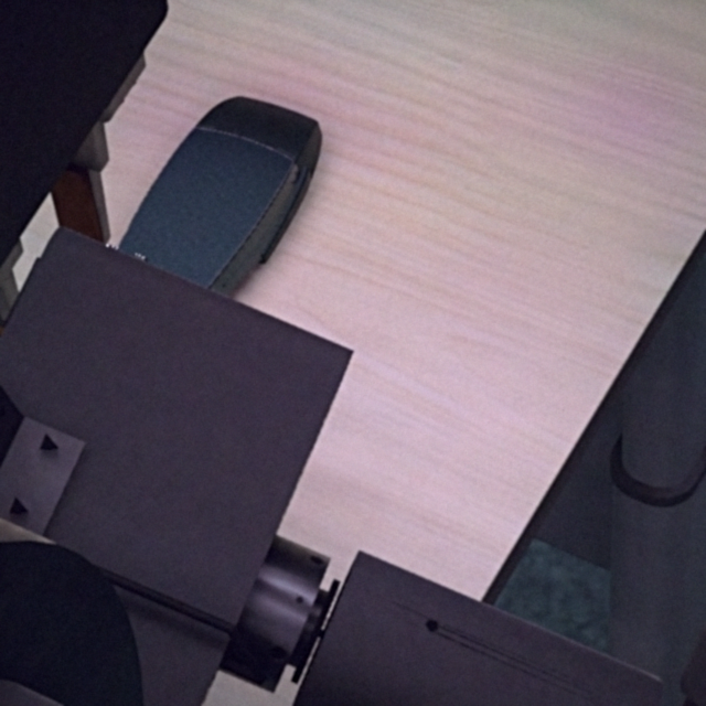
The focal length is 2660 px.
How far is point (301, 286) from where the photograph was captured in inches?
37.02

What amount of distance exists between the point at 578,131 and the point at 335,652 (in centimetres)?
37.0

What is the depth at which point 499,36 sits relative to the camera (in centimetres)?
100.4

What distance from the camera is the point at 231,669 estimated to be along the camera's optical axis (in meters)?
0.655

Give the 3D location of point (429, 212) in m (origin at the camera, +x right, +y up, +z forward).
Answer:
(0.028, 0.051, 0.956)

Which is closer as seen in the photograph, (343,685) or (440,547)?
(343,685)

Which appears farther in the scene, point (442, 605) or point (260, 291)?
point (260, 291)

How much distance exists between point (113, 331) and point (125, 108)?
338mm

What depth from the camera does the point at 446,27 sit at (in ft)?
3.308

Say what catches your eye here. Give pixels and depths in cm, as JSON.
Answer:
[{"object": "stapler", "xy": [205, 235], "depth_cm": 93.6}]

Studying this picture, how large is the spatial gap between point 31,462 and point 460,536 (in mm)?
254

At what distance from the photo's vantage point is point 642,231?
0.945m

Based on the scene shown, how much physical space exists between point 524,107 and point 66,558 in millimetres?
657

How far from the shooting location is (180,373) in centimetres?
66.7

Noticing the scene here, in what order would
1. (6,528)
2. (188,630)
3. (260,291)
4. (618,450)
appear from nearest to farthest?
(6,528) < (188,630) < (260,291) < (618,450)

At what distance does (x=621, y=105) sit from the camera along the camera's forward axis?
980mm

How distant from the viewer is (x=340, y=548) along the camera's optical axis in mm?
876

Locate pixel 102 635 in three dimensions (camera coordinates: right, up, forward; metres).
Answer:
(-0.034, -0.039, 0.364)
